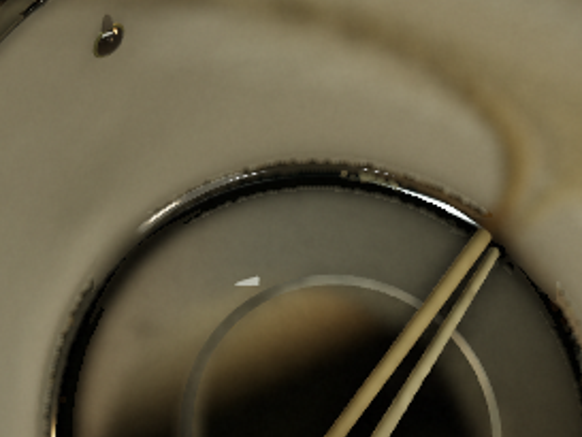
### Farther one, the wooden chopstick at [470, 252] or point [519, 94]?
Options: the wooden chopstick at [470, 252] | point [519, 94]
the wooden chopstick at [470, 252]

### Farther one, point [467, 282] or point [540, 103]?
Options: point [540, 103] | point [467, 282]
point [467, 282]

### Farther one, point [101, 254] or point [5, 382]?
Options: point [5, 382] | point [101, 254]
point [101, 254]

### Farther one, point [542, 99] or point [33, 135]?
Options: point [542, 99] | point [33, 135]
point [542, 99]

